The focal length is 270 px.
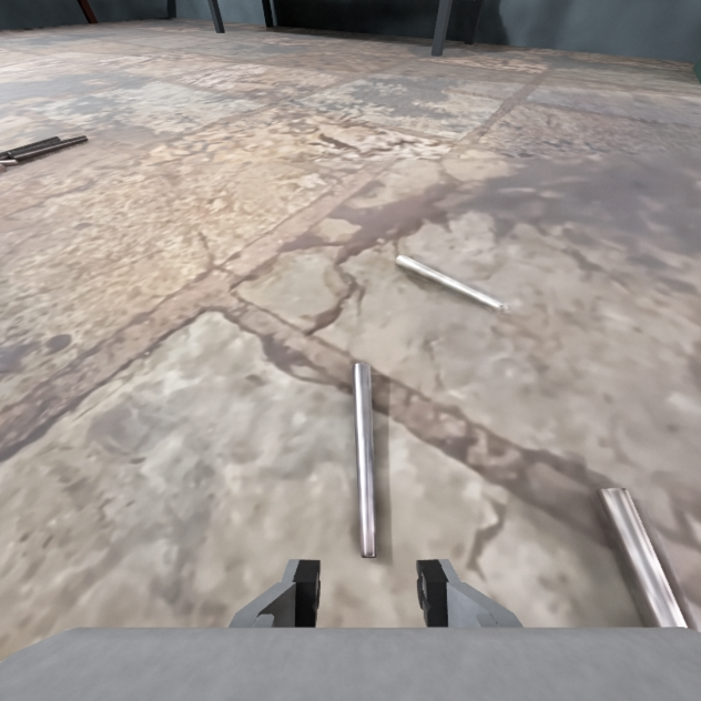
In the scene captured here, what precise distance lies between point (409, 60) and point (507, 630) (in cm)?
198.8

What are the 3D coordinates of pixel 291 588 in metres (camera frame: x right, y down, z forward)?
(-0.023, 0.094, 0.105)

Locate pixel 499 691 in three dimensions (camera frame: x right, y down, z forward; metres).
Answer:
(0.034, 0.078, 0.061)

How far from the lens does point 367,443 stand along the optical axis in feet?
0.731

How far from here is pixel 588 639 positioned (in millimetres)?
73

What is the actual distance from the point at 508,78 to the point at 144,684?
1.735 meters

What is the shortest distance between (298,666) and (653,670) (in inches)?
3.42

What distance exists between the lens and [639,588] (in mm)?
175

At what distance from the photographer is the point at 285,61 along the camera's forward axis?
4.255ft

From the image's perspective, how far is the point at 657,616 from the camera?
0.539 ft

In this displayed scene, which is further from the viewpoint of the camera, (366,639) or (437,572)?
(437,572)

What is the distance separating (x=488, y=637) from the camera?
74 millimetres

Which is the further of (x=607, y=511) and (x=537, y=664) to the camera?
(x=607, y=511)

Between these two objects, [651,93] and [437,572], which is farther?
[651,93]

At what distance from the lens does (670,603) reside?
6.43 inches

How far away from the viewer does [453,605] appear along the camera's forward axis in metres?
0.104

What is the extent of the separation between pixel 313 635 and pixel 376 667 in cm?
1.9

